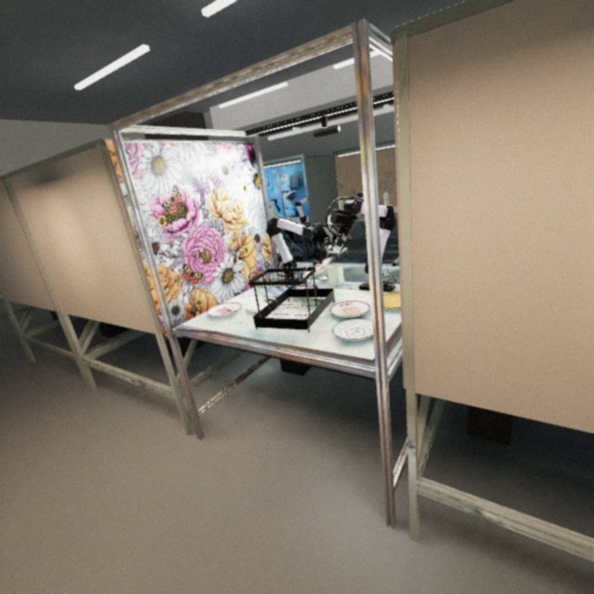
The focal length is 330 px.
Quick one: depth of the spot at pixel x=367, y=282? Answer in m. -> About 1.99m.
Between the white plate at x=224, y=312 and the black wire dish rack at x=260, y=323, which is further from where the shot was taken? -> The white plate.
depth of the spot at pixel x=344, y=341
Answer in m. -> About 1.37m.
Depth to the spot at pixel x=287, y=368, please. Answer in m. -> About 2.63m.
